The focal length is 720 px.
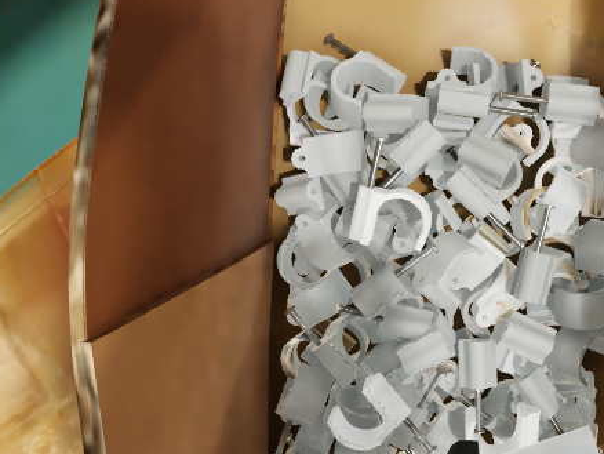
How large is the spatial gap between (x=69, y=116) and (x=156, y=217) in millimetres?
258

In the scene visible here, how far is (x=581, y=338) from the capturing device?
0.208 m

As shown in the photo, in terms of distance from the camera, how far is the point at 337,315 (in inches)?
9.77

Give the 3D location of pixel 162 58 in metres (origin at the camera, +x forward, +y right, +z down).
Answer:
(0.150, -0.031, -0.036)

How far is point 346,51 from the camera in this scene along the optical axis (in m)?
0.227

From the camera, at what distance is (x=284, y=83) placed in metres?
0.218

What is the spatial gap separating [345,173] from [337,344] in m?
0.053

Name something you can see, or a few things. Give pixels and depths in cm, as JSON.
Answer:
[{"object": "white plastic clip", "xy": [379, 395], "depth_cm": 21.0}, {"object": "white clips", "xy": [542, 377], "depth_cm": 21.5}]

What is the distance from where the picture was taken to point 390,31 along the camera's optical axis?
23.0cm

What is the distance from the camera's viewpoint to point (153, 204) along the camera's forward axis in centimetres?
15.9

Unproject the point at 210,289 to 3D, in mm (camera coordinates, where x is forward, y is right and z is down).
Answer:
(187, -24, 16)

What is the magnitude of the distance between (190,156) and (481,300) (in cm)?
10.5

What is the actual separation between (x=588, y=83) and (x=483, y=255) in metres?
0.068

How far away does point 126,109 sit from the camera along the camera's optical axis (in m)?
0.139

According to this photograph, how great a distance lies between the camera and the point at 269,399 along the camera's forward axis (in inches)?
10.18
